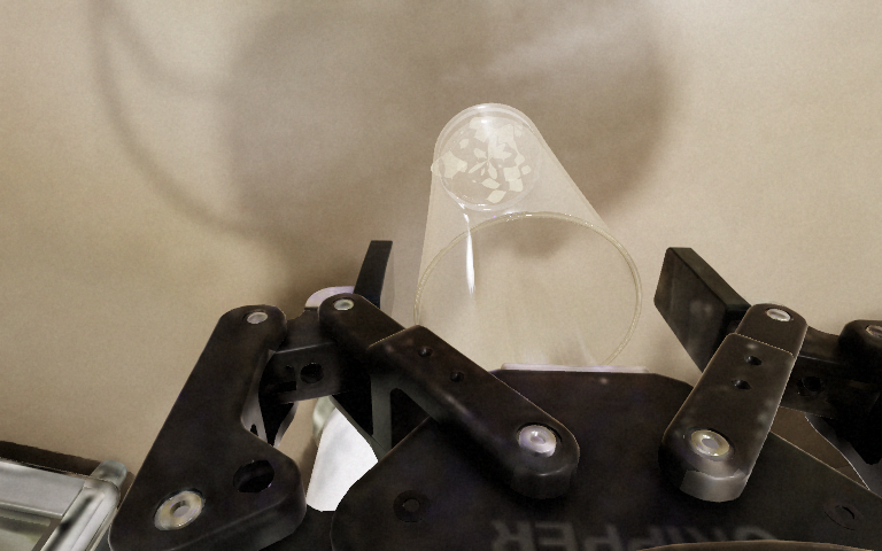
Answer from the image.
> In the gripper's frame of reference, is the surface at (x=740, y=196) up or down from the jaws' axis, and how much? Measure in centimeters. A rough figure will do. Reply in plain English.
You'd move 3 centimetres down.
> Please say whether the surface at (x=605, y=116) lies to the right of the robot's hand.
Yes.
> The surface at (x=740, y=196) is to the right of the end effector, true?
Yes.
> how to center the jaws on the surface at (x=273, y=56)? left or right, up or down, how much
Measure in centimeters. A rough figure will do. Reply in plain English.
Translate 12 centimetres left and 5 centimetres up.
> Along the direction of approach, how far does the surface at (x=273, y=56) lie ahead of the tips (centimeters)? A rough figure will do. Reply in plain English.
That'd be 14 centimetres.
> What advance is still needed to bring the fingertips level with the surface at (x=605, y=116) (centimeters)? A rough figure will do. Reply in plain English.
14 centimetres.
